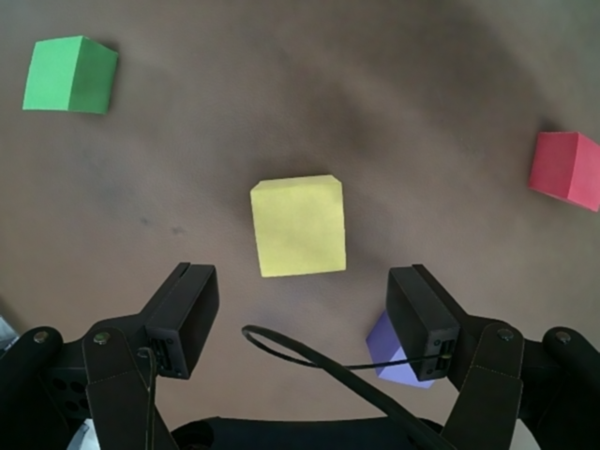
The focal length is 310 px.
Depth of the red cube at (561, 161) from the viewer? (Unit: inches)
8.1
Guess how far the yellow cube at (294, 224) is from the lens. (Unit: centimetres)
20.2
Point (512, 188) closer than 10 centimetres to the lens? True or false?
false
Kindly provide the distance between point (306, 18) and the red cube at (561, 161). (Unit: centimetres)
26.0
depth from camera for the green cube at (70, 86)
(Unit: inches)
6.8
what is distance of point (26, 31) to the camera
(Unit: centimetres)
20.4
